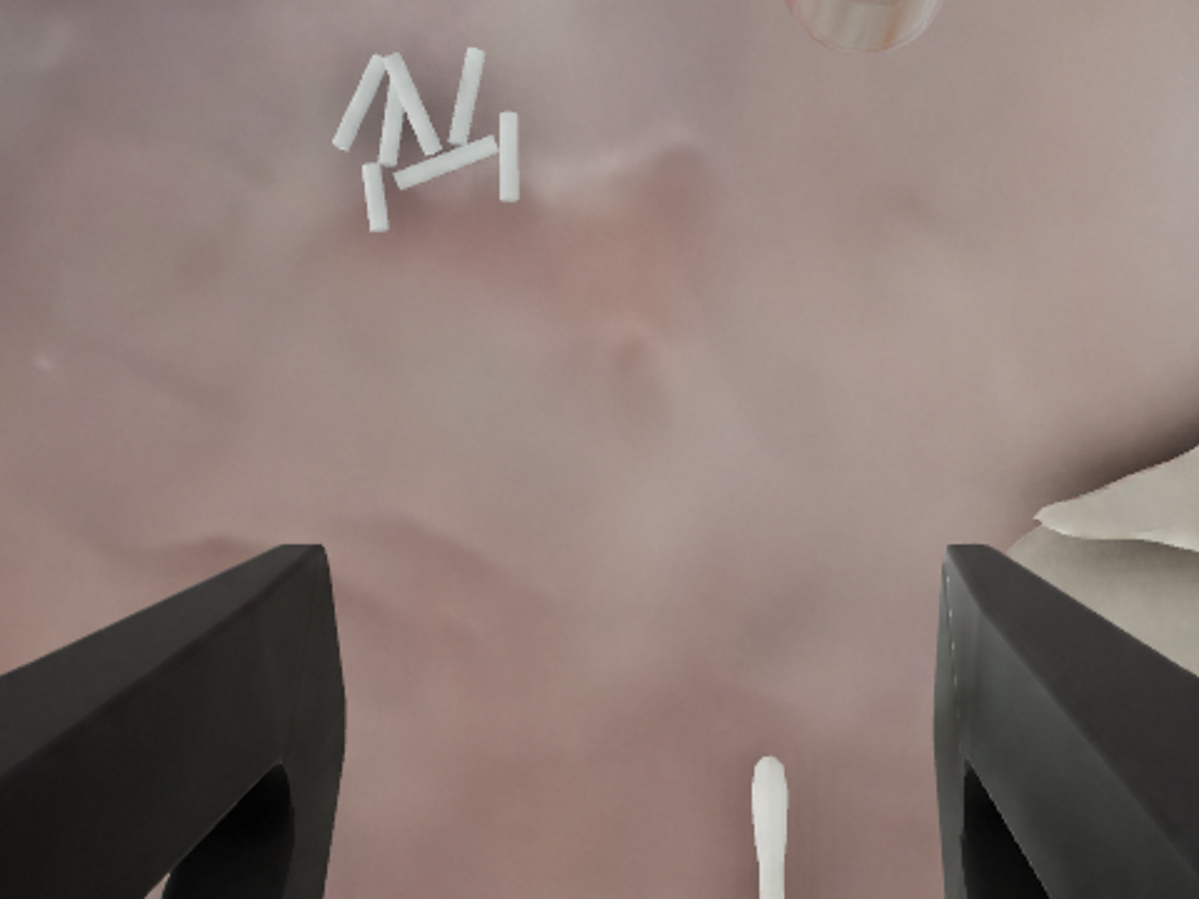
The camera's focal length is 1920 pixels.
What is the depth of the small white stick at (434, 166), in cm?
23.5
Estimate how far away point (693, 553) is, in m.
0.233
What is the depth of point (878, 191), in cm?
23.7
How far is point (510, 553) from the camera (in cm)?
23.3
